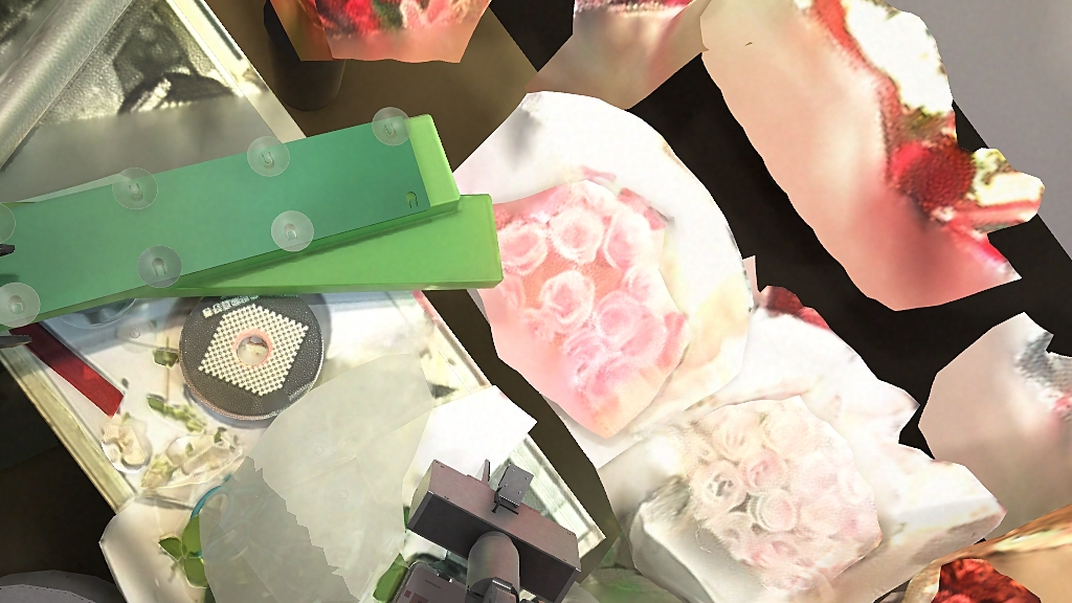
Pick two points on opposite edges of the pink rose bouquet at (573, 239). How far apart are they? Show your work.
True size: about 44.1 cm
Edge pixels: (487, 137), (706, 395)
Size in pixels = sqrt((706 - 487)^2 + (395 - 137)^2) = 338 px
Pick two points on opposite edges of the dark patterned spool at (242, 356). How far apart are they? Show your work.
True size: about 15.2 cm
Edge pixels: (179, 359), (323, 354)
Size in pixels = sqrt((323 - 179)^2 + (359 - 354)^2) = 144 px
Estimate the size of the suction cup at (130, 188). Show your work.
True size: about 4.3 cm
Edge pixels: (112, 188), (158, 188)
Size in pixels = 158 - 112 = 46 px
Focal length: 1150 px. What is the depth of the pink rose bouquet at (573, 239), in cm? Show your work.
Distance = focal length * true size / size in pixels = 1150 * 44.1 / 338 = 150.0 cm
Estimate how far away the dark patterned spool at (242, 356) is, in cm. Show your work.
Distance = focal length * true size / size in pixels = 1150 * 15.2 / 144 = 121.4 cm
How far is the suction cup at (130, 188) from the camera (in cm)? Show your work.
Distance = focal length * true size / size in pixels = 1150 * 4.3 / 46 = 107.5 cm
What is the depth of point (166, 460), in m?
1.234
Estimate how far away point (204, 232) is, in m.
1.166
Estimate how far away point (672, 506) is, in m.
1.502
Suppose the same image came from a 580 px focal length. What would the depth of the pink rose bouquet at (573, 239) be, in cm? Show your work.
Distance = focal length * true size / size in pixels = 580 * 44.1 / 338 = 75.7 cm
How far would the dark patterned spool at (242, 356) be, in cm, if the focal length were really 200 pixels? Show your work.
Distance = focal length * true size / size in pixels = 200 * 15.2 / 144 = 21.1 cm
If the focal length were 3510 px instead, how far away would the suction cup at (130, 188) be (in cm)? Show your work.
Distance = focal length * true size / size in pixels = 3510 * 4.3 / 46 = 328.1 cm
